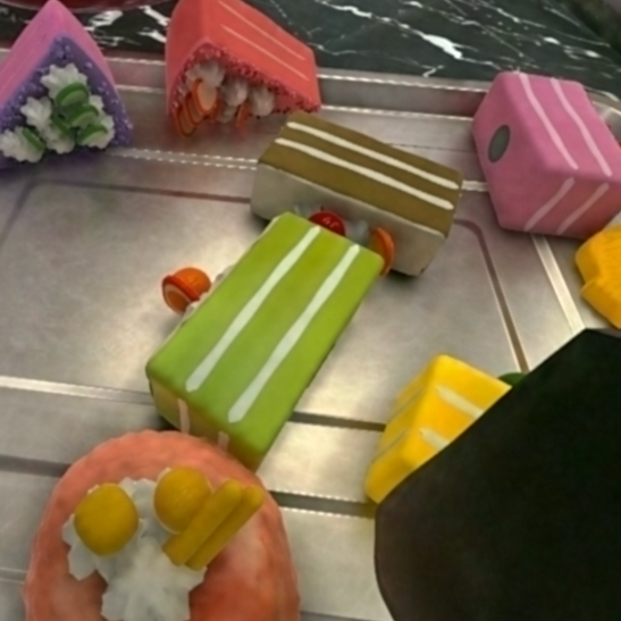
**Is it the case that the green striped cake at 234,333 lies farther from the camera than the pink striped cake at 527,132? Reply YES or NO.**
NO

**How far does the camera sit from the pink purple cake slice at 59,78?**
5.2 inches

**How far away does the red cake slice at 229,81 sit from the point where this was shot?**
6.6 inches

**Let me check the distance from the pink striped cake at 527,132 to the green striped cake at 234,333.**
5.4 inches

**What is the distance between the camera and the salmon pink round cake at 125,533?**
2.5 inches

**At what distance from the camera does pixel 274,176 appear?**
5.8 inches

**Check: pixel 526,148 nearer than 3 inches to camera? Reply YES or NO.**
NO

